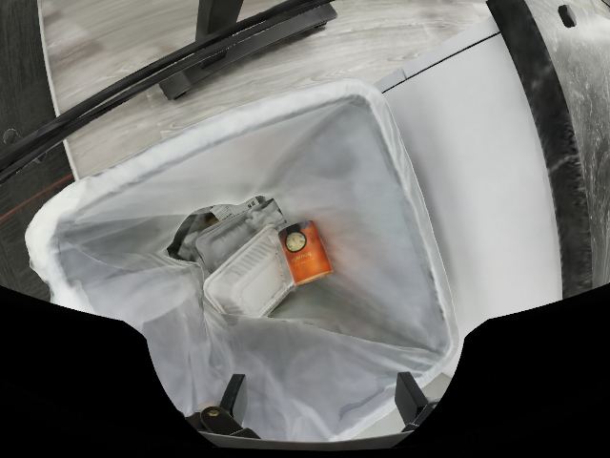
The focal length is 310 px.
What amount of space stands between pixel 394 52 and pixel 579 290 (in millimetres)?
1193

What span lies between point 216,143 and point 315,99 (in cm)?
10.1

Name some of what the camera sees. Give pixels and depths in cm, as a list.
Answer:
- white panel (397,73): 38.3 cm
- orange cylindrical container (299,249): 56.3 cm

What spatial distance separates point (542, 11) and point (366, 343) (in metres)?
0.44

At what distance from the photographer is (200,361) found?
0.36 meters

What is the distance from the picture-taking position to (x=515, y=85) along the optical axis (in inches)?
9.45

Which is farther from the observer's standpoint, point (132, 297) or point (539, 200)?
point (132, 297)

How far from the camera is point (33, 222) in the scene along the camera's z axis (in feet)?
0.63

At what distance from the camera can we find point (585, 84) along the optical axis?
20.9 centimetres

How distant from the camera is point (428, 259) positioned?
331 mm

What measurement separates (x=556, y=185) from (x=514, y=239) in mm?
112

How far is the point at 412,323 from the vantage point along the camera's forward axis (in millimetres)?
421

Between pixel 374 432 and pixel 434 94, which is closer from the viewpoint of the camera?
pixel 434 94

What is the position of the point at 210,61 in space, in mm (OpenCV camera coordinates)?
(-268, -472, 773)

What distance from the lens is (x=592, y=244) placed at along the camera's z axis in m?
0.21

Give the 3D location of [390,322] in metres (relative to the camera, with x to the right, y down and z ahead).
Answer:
(0.134, 0.148, 0.468)

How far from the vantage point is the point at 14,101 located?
659mm

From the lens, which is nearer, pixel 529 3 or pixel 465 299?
pixel 529 3
